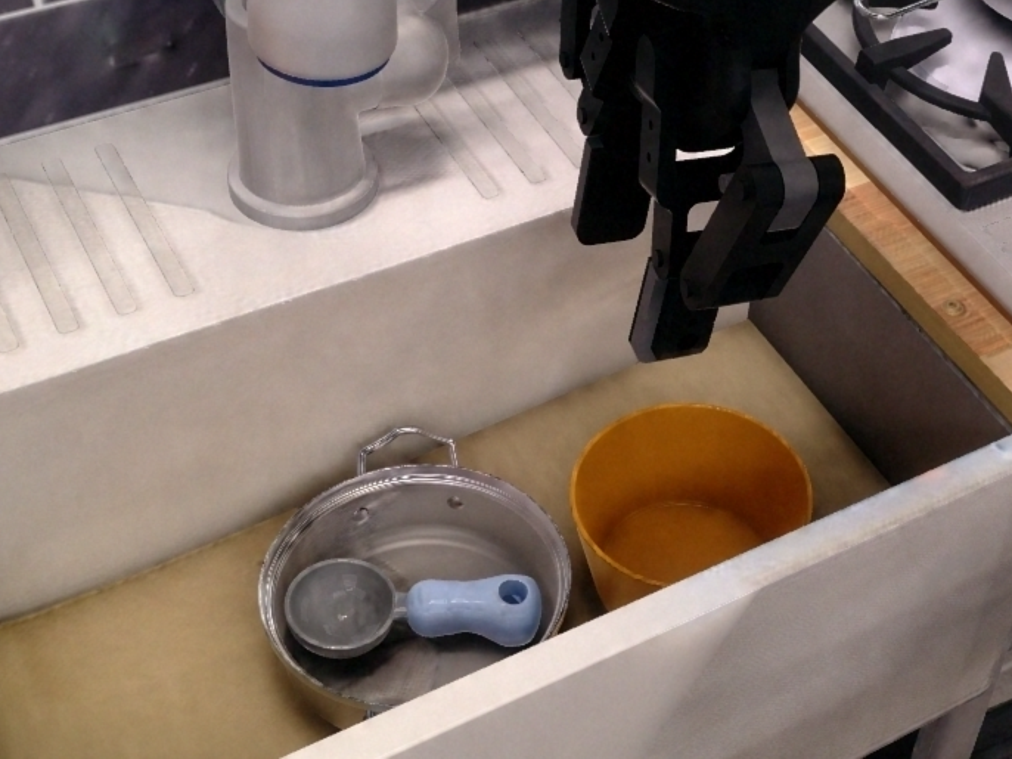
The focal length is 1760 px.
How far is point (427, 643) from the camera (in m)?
0.585
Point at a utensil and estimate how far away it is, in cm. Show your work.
Position in the image: (357, 615)
Opposite edges: (285, 608), (541, 608)
Size in pixels = 541 - 285 = 256 px
Physical size ≈ 8.4 cm
Distance = focal length · physical size / size in pixels = 1760 · 8.4 / 256 = 57.8 cm
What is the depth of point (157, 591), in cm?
60.1
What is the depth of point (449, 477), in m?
0.605
